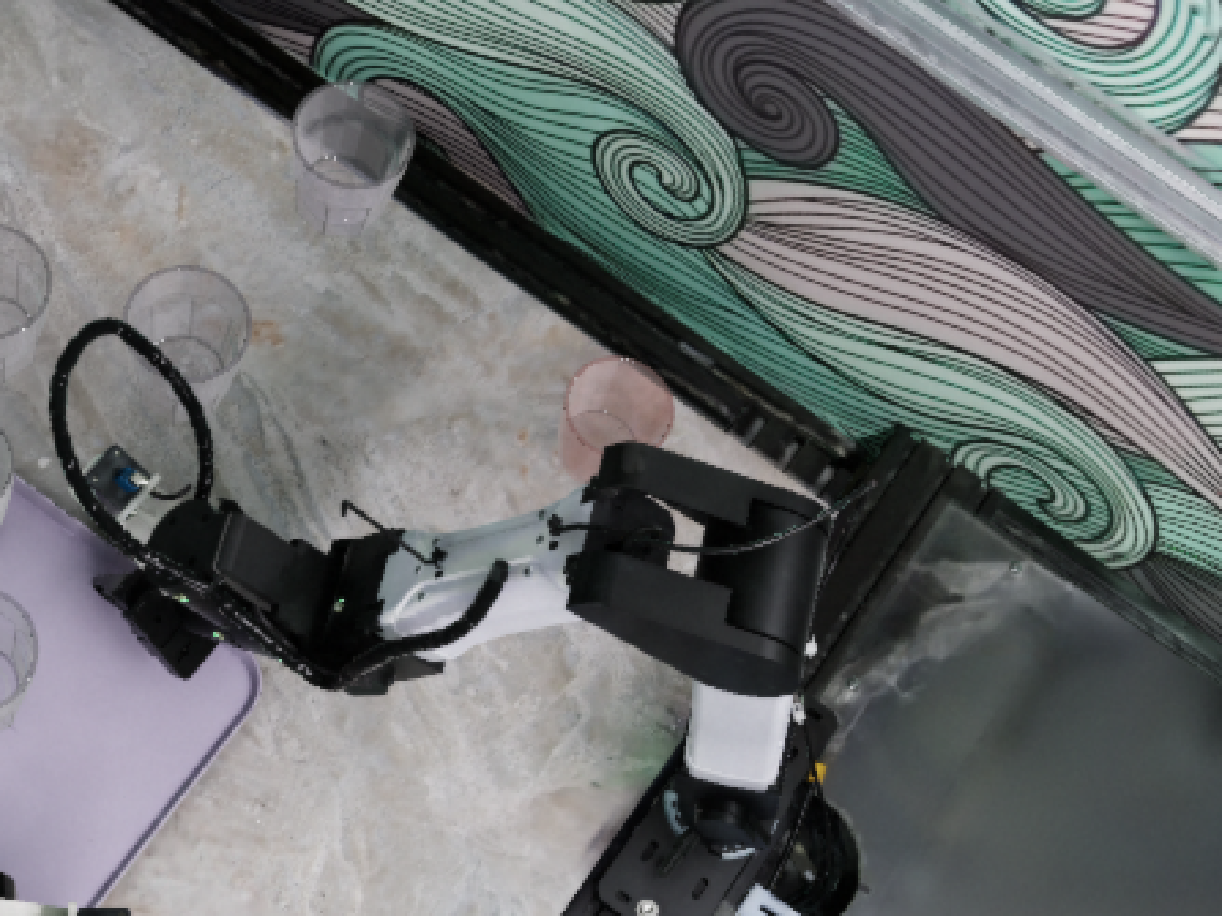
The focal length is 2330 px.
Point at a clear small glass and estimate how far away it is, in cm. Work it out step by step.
Pixel: (373, 151)
Edge pixels: (344, 235), (357, 79)
Size in the image = √((357 - 344)² + (235 - 79)²) = 157 px
Real size ≈ 10.9 cm
Distance from the camera = focal length × real size / size in the image = 2330 × 10.9 / 157 = 161.8 cm
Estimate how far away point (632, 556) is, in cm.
115.8
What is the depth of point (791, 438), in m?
1.643
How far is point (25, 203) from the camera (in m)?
1.620
